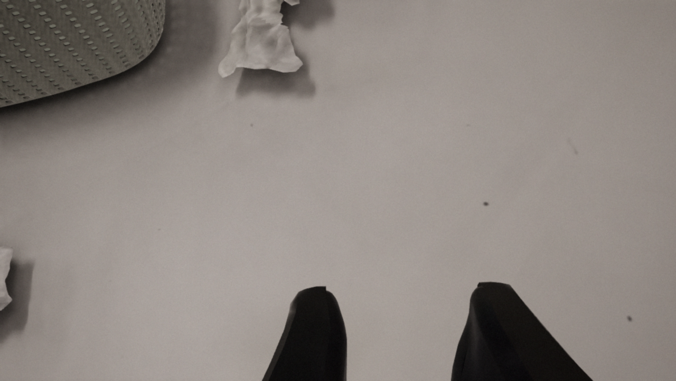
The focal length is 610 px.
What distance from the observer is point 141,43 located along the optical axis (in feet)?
1.16

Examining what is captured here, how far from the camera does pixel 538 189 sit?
306mm

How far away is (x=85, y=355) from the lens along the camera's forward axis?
29.7 centimetres

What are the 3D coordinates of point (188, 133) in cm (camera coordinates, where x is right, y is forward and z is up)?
(-8.5, 35.0, 3.3)

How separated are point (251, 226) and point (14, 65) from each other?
0.20 metres

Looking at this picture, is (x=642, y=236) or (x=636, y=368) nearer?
(x=636, y=368)

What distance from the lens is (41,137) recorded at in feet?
1.19

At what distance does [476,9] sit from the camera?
0.36m

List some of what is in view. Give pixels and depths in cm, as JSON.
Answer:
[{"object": "crumpled white tissue", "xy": [262, 31], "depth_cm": 34.9}]

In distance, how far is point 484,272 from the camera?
0.29m

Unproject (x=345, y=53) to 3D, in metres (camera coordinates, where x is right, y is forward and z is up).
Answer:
(0.004, 0.362, 0.081)

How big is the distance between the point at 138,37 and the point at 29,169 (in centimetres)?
9.8

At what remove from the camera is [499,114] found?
329 mm

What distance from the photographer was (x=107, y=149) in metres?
0.35

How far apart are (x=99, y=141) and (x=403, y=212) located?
0.18m

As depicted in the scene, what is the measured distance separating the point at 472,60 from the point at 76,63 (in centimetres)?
22.4

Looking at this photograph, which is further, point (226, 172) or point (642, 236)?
point (226, 172)

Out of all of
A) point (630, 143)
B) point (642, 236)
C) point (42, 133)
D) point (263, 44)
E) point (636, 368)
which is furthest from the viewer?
point (42, 133)
